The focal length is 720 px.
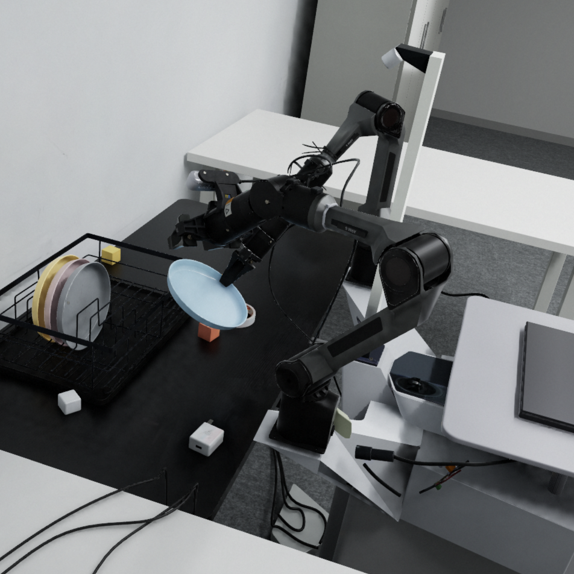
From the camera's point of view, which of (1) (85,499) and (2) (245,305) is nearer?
(1) (85,499)

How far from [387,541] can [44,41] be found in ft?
4.083

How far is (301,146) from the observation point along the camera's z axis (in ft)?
8.723

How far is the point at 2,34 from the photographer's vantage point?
54.51 inches

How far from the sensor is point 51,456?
1.233m

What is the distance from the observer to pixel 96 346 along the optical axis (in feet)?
4.315

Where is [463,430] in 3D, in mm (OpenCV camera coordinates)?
(293, 237, 1197)

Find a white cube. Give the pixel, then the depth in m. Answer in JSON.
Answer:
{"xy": [70, 401], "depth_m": 1.321}

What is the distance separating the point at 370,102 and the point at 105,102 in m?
0.725

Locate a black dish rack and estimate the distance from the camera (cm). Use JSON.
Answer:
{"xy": [144, 324], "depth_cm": 160.9}

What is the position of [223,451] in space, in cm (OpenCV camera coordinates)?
(-11.4, 29.6, 130.1)

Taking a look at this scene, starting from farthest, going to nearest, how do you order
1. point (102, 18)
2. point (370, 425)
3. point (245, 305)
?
point (102, 18) → point (245, 305) → point (370, 425)

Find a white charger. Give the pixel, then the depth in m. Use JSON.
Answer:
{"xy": [206, 444], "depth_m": 1.272}

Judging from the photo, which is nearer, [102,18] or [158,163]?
[102,18]

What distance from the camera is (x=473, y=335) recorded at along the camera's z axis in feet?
4.810

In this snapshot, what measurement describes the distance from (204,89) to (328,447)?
1.631 m

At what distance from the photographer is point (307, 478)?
2.223 meters

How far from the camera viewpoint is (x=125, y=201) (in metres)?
2.081

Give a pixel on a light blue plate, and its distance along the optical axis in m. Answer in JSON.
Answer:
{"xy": [226, 305], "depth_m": 1.467}

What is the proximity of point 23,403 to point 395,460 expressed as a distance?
694 mm

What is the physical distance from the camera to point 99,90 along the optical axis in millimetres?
1776
